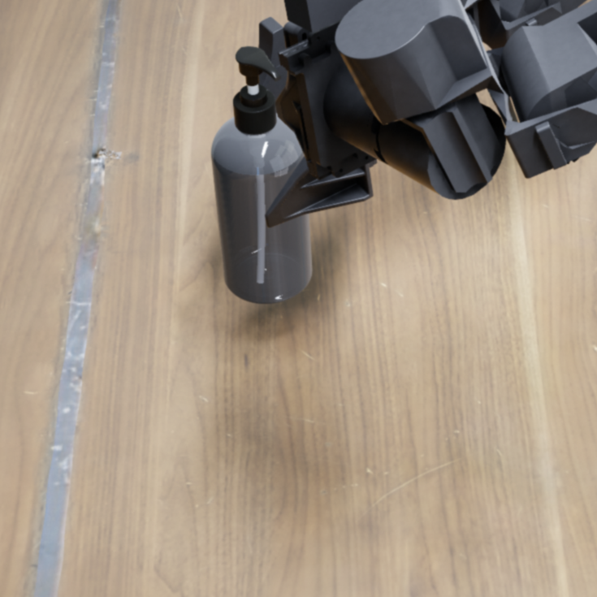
The point at (263, 367) has a depth from the camera of five feet.
Between the point at (263, 326) and the point at (124, 45), the one lying at greater depth is the point at (124, 45).
The distance from the camera to the point at (167, 378) is five feet.
Seen from the camera, the point at (390, 188) lies at a depth of five feet.
From where the picture was taken, the point at (193, 204) is about five feet away.
Along the camera's viewing axis, the point at (36, 465) is four feet out.
